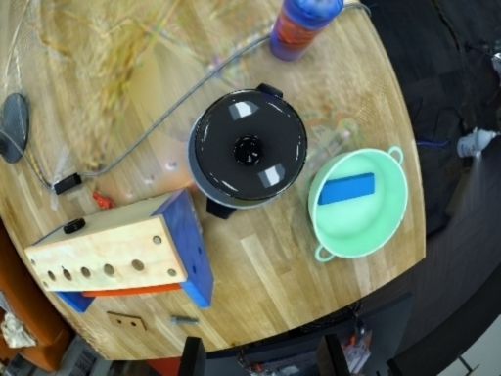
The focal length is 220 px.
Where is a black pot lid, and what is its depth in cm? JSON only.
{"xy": [250, 146], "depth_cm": 19.6}
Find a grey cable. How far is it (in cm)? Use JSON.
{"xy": [75, 181], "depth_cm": 26.6}
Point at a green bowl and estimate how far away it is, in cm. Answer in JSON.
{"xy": [332, 226], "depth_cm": 31.9}
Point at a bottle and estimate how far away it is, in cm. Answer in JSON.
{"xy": [290, 38], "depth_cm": 19.1}
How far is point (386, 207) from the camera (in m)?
0.300
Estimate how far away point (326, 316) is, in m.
0.382
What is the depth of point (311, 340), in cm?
37.2
